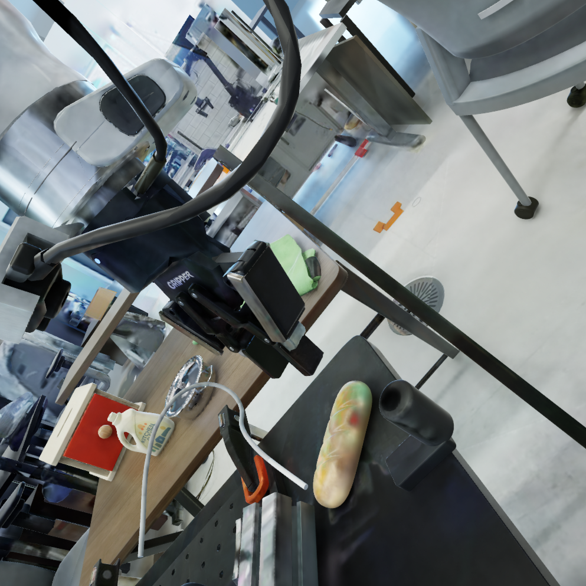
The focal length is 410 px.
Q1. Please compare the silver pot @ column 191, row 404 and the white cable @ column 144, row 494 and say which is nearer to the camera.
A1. the white cable

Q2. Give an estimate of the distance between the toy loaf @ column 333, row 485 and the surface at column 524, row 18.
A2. roughly 32.8in

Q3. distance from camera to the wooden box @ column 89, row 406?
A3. roughly 29.3in

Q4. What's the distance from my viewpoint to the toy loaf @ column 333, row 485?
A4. roughly 11.8in

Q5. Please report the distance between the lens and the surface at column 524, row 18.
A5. roughly 28.6in

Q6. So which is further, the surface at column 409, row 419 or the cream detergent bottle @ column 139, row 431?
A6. the cream detergent bottle @ column 139, row 431

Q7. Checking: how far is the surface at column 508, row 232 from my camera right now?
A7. roughly 49.6in

